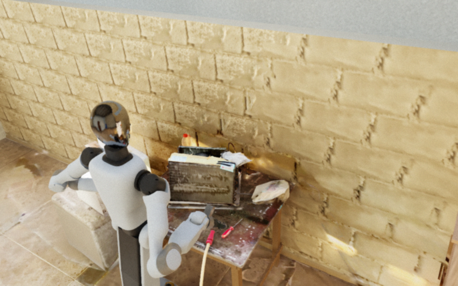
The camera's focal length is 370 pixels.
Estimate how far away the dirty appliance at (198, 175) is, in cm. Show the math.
Actual size: about 48.2 cm
Opposite edges: (166, 174), (241, 177)
Apparent size = sqrt((241 - 166)^2 + (177 - 174)^2) = 75 px
Depth = focal length * actual size / apparent size = 370 * 48.2 / 75 = 237.8 cm
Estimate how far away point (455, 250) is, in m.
1.691
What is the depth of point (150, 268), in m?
1.508
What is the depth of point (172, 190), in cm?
229.6
